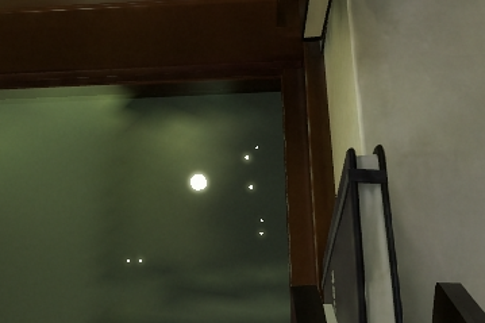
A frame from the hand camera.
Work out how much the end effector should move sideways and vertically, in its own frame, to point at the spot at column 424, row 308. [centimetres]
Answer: Right by 5.7 centimetres and down by 6.3 centimetres.
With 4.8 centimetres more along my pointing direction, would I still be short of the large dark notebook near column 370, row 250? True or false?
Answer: True.
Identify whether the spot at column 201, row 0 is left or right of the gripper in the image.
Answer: Left.
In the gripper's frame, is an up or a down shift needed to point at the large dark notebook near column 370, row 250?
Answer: Down.
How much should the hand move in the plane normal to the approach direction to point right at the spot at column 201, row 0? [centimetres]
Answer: Left by 8.6 centimetres and up by 11.4 centimetres.
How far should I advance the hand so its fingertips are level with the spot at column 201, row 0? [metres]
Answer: 0.397 metres.
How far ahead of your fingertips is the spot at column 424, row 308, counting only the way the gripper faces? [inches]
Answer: 5.4 inches.
